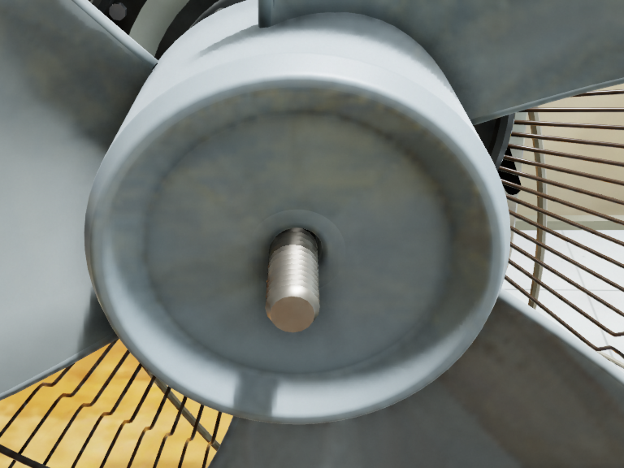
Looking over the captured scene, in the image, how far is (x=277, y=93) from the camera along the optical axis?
10.4 cm

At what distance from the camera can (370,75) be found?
10.4 centimetres

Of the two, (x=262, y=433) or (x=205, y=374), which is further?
(x=262, y=433)

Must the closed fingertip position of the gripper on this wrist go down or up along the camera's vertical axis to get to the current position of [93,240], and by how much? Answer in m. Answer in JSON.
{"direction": "up", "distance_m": 0.031}

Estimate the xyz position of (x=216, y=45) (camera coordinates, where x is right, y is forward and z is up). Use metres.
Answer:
(-0.015, 0.115, 0.029)

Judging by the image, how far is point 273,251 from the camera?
119 millimetres

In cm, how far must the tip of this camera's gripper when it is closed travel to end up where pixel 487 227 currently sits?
4.9

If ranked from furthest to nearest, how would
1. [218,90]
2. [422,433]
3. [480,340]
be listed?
1. [422,433]
2. [480,340]
3. [218,90]

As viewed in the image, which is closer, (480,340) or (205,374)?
(205,374)

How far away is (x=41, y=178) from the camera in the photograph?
146 millimetres

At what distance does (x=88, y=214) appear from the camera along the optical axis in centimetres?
11.5

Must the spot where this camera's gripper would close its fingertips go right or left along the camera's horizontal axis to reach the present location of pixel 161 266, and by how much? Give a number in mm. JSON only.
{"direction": "left", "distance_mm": 20}

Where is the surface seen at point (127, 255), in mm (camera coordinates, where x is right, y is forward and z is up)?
(-29, 119, -3)

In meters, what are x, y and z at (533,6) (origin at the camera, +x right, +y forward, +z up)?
(0.039, 0.135, 0.040)

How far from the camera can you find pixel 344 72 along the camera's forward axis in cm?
10.3

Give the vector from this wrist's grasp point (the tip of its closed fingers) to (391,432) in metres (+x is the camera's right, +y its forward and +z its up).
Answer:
(0.023, 0.088, -0.016)

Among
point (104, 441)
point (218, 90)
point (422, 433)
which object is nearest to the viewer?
point (218, 90)

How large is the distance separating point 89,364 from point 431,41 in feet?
1.843

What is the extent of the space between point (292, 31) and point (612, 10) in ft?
0.198

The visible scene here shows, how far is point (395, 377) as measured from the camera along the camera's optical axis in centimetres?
13.1

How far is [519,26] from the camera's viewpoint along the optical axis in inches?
5.38

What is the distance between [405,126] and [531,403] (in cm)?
8.4

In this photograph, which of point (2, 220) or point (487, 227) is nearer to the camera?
point (487, 227)

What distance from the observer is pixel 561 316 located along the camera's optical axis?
5.913 feet

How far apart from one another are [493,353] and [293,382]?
4.8cm

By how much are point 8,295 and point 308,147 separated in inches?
2.86
